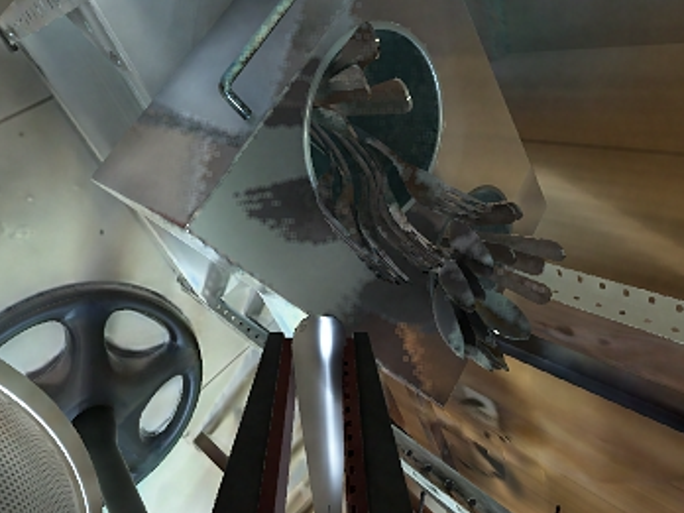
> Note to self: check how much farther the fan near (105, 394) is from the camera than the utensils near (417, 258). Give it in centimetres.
Looks like 46.4 centimetres.
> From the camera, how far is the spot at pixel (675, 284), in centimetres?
Roughly 50.0 centimetres.
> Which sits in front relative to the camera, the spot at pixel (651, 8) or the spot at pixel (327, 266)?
The spot at pixel (327, 266) is closer.
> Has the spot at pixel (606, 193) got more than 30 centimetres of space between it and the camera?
yes
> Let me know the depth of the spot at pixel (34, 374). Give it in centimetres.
Maybe 71.4 centimetres.
